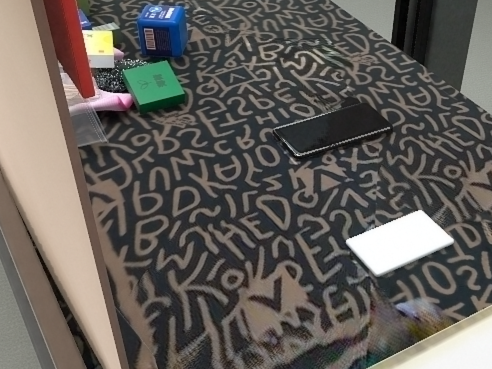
Input: I need the width of the blue plastic container located at column 161, row 39.
[A] 6.7 centimetres [B] 3.1 centimetres
Output: A
